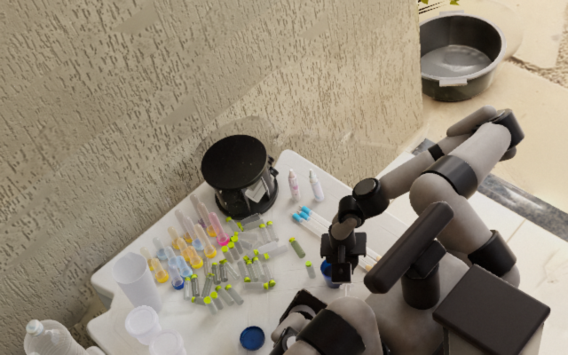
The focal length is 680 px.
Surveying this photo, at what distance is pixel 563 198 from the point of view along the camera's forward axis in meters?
2.52

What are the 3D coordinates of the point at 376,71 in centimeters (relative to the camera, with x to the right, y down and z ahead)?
(32.6, -37.3, 239.1)

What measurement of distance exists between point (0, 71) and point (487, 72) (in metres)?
2.00

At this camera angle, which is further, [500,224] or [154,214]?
[500,224]

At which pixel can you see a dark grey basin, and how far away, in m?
(447,67), 3.075 m

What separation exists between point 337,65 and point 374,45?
18.1cm

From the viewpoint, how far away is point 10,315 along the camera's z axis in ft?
5.74

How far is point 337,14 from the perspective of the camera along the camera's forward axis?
2084 millimetres

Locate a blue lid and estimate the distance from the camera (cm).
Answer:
(253, 342), 162.8 cm

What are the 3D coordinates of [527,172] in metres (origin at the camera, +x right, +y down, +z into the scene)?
(0.941, -0.019, 2.625)

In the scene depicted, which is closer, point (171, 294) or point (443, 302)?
point (443, 302)

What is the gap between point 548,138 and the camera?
8.892 feet

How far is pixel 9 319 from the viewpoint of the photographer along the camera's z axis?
1.75m

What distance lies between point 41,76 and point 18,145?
0.17 metres

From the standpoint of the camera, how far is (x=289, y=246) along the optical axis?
1789mm

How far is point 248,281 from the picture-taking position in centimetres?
173.5

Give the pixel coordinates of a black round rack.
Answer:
[240,160]

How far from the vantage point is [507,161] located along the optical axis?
267.7cm

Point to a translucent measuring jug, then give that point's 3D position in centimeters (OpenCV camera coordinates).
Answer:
[128,278], at (-39.0, 25.2, 170.1)

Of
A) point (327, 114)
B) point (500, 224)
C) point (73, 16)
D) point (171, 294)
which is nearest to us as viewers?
point (73, 16)

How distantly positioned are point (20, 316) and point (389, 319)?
3.657 ft
